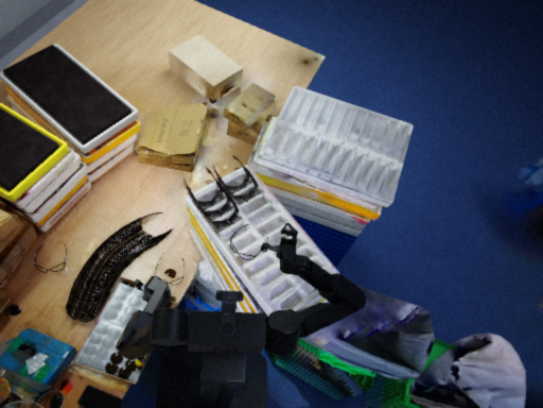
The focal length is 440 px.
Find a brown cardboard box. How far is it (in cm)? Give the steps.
Location: (177, 139)
Opposite edges: (145, 126), (199, 139)
Size in pixels = √((199 − 145)² + (139 − 126)²) = 56 px
Physical size ≈ 32.0 cm
Depth = focal length × physical size / size in pixels = 440 × 32.0 / 56 = 251.4 cm
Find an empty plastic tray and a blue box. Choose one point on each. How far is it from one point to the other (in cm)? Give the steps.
Empty plastic tray: at (318, 156), depth ≈ 222.5 cm
Blue box: at (17, 355), depth ≈ 183.0 cm
Gap in the image plane ≈ 156.2 cm
Depth gap = 222.5 − 183.0 = 39.5 cm
Total distance = √(gap in the image plane² + depth gap²) = √(156.2² + 39.5²) = 161.1 cm
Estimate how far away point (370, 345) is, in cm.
220.4
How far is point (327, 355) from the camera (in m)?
2.286
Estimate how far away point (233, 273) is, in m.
1.953
